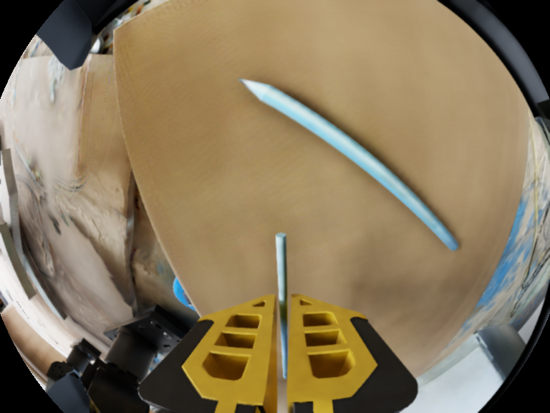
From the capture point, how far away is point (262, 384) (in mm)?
31

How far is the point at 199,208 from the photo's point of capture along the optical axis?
0.09 m

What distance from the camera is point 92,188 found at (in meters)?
0.13

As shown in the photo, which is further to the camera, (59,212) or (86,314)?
(86,314)

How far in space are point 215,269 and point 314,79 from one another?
10.4 cm

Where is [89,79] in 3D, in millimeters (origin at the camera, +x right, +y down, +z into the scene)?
(-151, -103, 92)

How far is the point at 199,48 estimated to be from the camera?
0.06 meters

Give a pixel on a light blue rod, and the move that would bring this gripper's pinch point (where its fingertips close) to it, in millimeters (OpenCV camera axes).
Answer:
(322,126), offset (14, -73, -18)

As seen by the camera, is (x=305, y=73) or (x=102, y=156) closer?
(x=305, y=73)

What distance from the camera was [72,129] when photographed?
106 mm

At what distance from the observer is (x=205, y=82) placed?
0.226 feet

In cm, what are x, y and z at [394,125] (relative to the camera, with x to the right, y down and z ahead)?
(5.3, -3.6, 7.5)

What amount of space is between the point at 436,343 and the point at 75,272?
49.8 centimetres

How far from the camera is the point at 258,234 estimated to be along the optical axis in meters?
0.10

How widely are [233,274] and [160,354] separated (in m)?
0.35

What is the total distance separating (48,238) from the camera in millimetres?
153

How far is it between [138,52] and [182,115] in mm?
43

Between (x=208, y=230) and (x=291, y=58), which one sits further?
(x=208, y=230)
